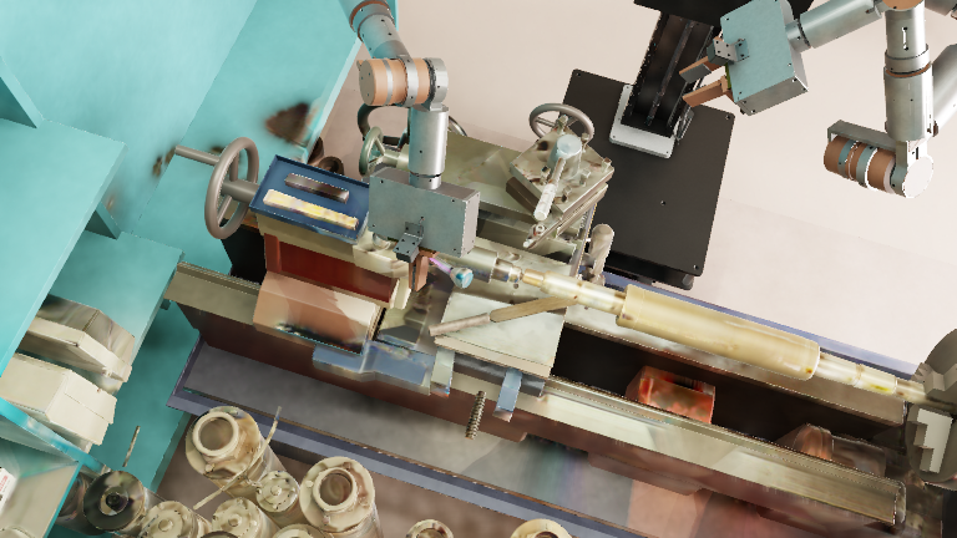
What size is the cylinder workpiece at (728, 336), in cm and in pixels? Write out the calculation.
Real span ≈ 30.0 cm
Edges: (624, 305), (817, 364)
Span in pixels = sqrt((817 - 624)^2 + (364 - 305)^2) = 202 px
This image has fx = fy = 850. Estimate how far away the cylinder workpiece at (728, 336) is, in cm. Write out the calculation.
Distance from the camera = focal length * real span / span in pixels = 850 * 30.0 / 202 = 126.2 cm
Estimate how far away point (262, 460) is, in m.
1.628
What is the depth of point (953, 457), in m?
1.236
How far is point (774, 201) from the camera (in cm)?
271.0
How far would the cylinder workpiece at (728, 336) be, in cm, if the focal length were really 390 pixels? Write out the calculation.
Distance from the camera = focal length * real span / span in pixels = 390 * 30.0 / 202 = 57.9 cm
